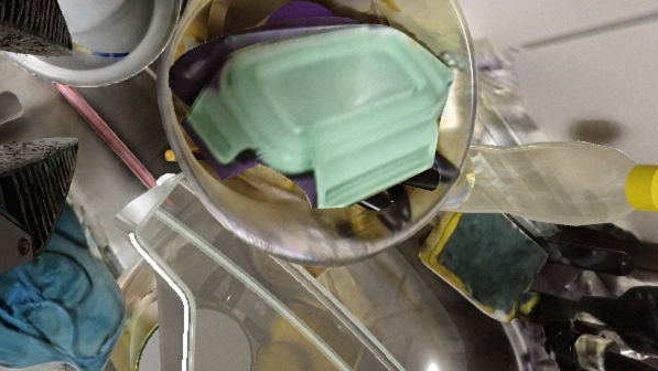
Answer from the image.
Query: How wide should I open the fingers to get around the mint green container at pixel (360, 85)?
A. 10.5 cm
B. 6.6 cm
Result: A
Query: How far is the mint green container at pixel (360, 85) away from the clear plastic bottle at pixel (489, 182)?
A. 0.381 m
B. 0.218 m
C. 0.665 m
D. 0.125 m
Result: D
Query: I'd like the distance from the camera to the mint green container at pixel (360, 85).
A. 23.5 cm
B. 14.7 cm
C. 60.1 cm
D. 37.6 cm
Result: D
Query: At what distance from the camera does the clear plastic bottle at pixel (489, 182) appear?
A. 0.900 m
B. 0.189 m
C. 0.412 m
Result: C
